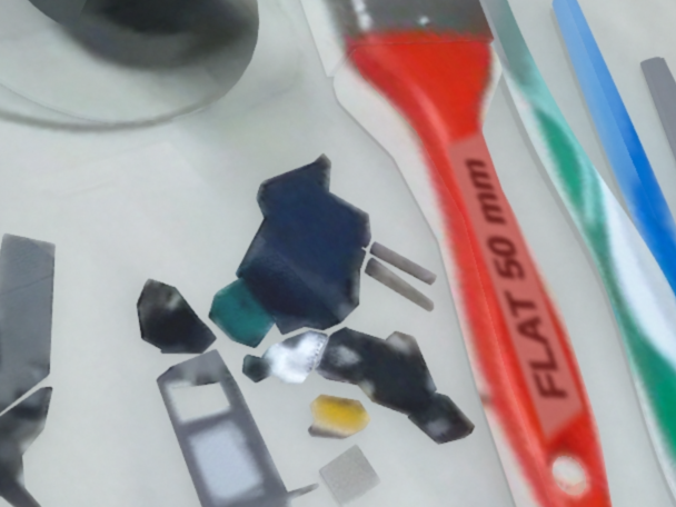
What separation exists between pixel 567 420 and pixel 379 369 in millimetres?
42

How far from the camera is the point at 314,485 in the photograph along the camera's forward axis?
9.14 inches

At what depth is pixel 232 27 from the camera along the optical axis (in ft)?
0.923

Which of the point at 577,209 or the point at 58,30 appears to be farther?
the point at 577,209

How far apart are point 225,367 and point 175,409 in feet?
0.048

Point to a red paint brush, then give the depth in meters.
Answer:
(519, 331), 0.262 meters

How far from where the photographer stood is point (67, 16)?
0.255 meters

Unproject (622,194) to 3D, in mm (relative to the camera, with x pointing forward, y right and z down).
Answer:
(319, 76, -16)

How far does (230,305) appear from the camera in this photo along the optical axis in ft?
0.797

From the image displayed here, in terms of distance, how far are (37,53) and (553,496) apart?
0.141 meters

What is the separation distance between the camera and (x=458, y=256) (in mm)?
272

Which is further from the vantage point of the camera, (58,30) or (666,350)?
(666,350)

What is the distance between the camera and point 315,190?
0.269 m

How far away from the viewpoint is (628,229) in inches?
11.69

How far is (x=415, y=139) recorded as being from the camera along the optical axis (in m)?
0.279

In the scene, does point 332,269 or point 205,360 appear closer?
point 205,360

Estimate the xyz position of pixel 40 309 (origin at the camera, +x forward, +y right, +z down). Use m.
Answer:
(0.224, -0.055, 0.010)

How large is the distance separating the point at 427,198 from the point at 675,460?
0.272 feet
